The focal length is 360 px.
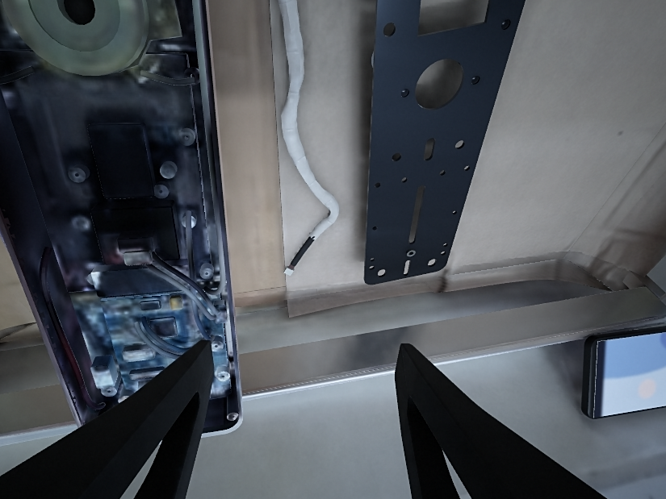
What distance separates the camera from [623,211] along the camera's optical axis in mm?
361

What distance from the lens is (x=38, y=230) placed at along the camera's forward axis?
0.461 feet

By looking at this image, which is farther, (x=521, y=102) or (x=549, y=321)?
(x=549, y=321)

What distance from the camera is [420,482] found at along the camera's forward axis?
9.0 centimetres

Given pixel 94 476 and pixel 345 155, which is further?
pixel 345 155

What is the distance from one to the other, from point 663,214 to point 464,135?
0.816ft

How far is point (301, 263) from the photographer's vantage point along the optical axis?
0.320m

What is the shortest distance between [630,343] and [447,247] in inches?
7.46

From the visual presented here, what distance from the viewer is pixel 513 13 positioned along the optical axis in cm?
18.1

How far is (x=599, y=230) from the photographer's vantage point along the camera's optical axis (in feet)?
1.250

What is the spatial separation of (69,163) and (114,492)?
12.6 cm

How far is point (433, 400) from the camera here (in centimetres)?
8.2

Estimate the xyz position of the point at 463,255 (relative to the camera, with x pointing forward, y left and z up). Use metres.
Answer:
(0.367, -0.127, -0.005)

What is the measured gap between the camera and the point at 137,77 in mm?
128

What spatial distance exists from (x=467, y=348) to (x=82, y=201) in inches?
11.46

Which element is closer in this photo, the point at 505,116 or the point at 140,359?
the point at 140,359

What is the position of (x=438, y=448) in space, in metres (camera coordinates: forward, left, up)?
(0.094, -0.026, -0.050)
